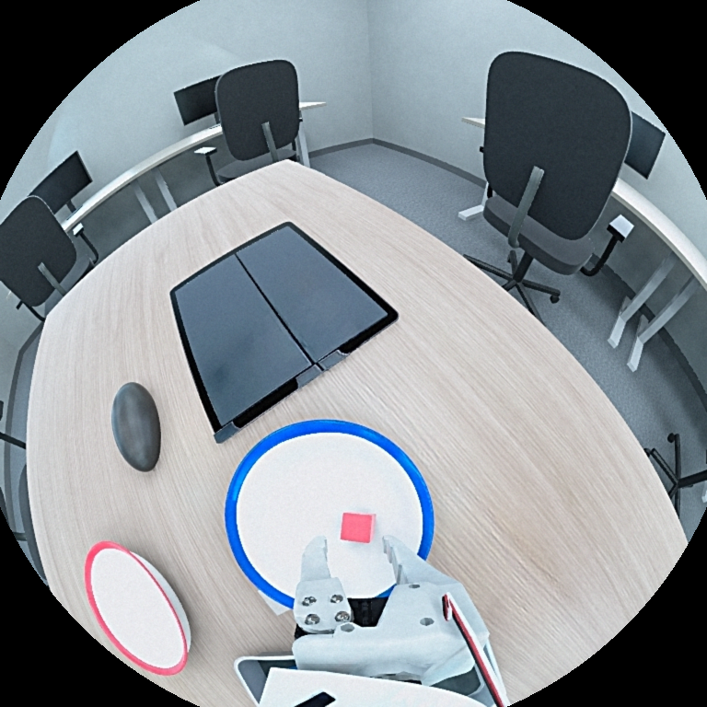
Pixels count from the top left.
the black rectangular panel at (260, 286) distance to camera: 0.295 m.
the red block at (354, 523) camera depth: 0.153 m.
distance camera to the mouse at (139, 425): 0.191 m.
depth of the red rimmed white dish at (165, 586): 0.119 m.
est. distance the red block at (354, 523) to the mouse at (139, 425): 0.215 m.
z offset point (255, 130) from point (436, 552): 0.816 m.
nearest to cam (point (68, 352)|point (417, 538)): Point (417, 538).
